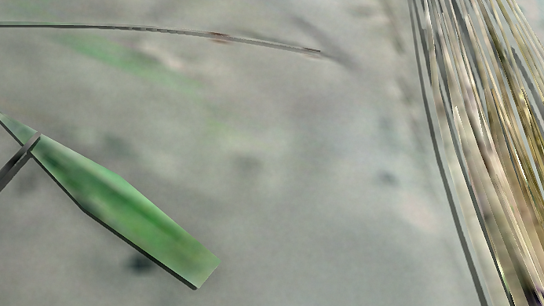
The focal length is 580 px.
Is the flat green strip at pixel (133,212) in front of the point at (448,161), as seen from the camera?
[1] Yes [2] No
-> 1
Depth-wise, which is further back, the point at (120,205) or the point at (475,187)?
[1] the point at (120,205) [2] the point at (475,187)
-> 2
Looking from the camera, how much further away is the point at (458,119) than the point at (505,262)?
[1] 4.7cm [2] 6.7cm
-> 1
